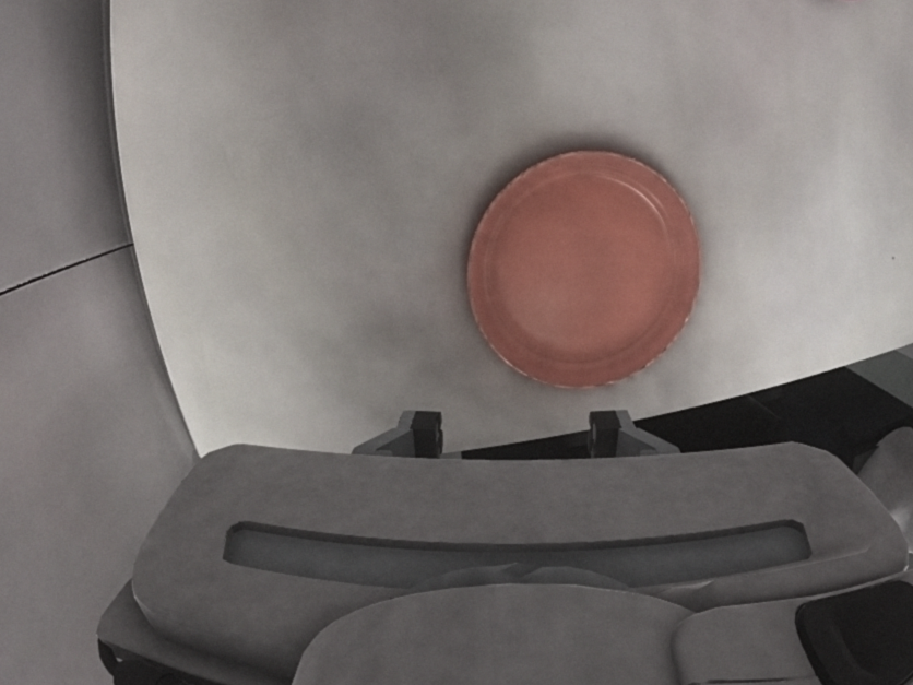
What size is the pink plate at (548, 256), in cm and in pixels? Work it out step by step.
Physical span ≈ 20.1 cm
Edges: (584, 151), (584, 387)
Span in pixels = 387 - 151 = 236 px
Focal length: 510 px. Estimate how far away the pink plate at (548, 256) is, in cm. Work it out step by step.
Depth = focal length × physical span / span in pixels = 510 × 20.1 / 236 = 43.4 cm
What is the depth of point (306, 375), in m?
0.423
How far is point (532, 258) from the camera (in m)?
0.418
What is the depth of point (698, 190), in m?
0.427
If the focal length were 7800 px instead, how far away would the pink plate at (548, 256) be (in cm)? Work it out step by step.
Depth = focal length × physical span / span in pixels = 7800 × 20.1 / 236 = 664.3 cm
